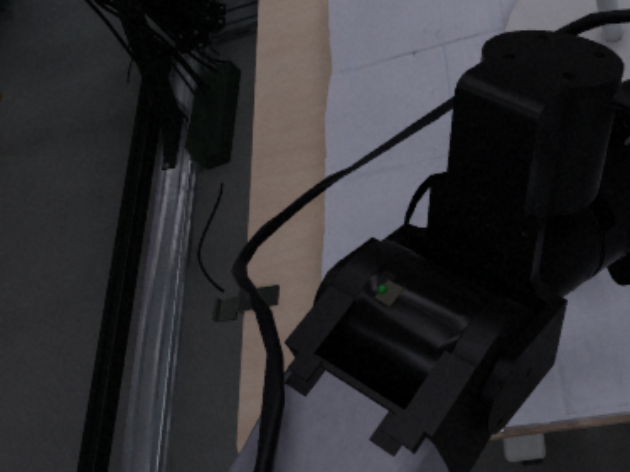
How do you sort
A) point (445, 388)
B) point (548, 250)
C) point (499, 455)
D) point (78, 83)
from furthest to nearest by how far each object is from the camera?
point (78, 83) > point (499, 455) > point (548, 250) > point (445, 388)

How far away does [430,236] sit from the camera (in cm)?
31.0

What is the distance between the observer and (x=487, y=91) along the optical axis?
256 millimetres

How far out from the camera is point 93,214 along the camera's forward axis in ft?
5.865

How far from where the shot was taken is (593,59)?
272mm

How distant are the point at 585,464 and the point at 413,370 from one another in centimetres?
99.7

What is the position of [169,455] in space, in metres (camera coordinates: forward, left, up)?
(1.476, 0.258, -0.398)

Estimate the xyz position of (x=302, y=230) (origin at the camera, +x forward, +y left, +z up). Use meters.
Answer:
(0.745, 0.011, 0.007)

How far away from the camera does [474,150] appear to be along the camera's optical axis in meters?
0.271

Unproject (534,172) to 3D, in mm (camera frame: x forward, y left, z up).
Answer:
(262, -81, 23)

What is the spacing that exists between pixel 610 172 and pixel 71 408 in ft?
4.849

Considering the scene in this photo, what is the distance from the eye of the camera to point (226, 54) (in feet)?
5.821

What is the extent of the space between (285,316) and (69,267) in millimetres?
1160

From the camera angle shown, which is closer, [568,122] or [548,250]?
[568,122]

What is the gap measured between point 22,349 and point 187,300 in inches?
16.18

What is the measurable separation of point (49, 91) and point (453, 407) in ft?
6.427

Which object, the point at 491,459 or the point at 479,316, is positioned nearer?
the point at 479,316

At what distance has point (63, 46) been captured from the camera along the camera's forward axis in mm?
2056

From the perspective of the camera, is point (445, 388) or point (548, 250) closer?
point (445, 388)

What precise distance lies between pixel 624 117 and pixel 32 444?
1543 mm

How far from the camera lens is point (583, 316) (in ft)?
1.872

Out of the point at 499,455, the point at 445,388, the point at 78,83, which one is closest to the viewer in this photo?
the point at 445,388

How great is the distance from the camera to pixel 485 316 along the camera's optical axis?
259mm
